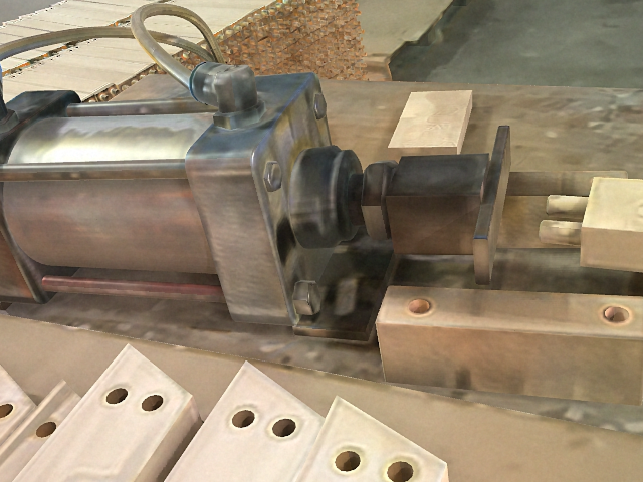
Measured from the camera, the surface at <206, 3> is 1.564 metres away.
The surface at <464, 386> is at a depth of 0.317 metres.
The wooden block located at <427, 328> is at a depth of 0.304 metres.
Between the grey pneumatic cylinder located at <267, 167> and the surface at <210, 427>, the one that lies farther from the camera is the grey pneumatic cylinder located at <267, 167>.
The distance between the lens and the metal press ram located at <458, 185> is 0.328 metres.
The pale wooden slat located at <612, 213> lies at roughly 0.310 metres from the camera.
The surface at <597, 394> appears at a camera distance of 0.298 metres.
